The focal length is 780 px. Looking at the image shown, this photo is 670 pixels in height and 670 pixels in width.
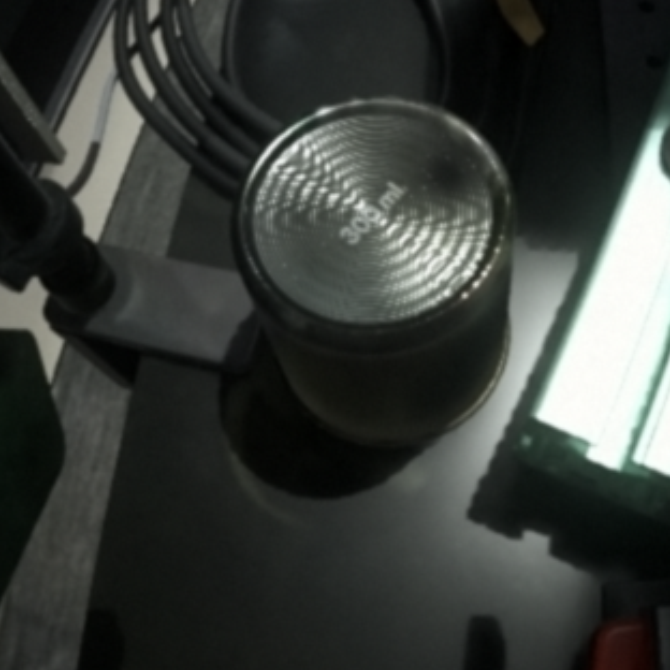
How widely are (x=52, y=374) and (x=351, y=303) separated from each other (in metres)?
1.163

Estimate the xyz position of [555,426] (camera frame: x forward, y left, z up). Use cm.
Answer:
(15.3, -4.4, -1.9)

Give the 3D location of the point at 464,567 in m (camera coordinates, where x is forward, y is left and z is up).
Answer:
(0.194, -0.033, -0.060)

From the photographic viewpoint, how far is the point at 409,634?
7.47 inches

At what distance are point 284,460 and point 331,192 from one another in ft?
0.268

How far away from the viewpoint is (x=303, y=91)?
0.253m

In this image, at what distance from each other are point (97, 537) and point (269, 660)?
100.4cm

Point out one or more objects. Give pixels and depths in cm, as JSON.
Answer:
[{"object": "metal container", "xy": [424, 316], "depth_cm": 14.5}]

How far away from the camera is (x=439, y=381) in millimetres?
171

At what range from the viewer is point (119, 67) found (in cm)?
25.9

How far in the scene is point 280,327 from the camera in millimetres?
154

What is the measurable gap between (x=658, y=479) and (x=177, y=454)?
0.126 metres

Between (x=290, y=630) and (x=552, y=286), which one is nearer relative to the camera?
(x=290, y=630)

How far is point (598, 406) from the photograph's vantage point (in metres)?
0.153

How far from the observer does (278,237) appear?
0.515 ft

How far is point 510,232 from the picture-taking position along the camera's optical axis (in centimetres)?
14.9
